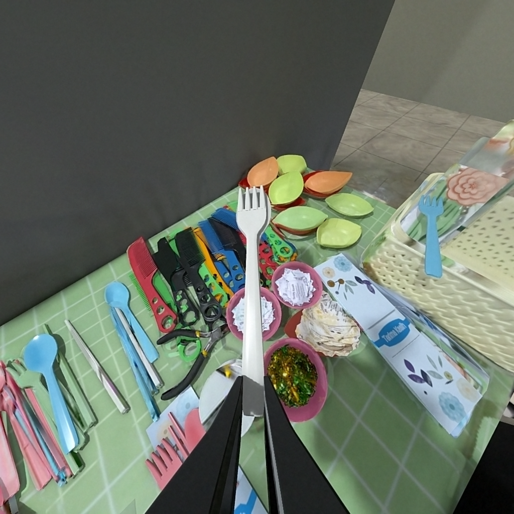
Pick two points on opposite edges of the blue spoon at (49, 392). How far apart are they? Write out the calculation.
Real size ≈ 16.2 cm
Edge pixels: (36, 335), (63, 451)
Size in pixels = √((63 - 36)² + (451 - 335)²) = 119 px
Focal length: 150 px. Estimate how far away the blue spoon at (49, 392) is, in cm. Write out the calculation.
Depth = focal length · real size / size in pixels = 150 · 16.2 / 119 = 20.4 cm
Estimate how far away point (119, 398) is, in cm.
19.9
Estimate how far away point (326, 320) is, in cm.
21.3
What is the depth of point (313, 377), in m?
0.182
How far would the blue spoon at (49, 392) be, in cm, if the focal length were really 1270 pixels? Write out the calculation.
Depth = focal length · real size / size in pixels = 1270 · 16.2 / 119 = 172.9 cm
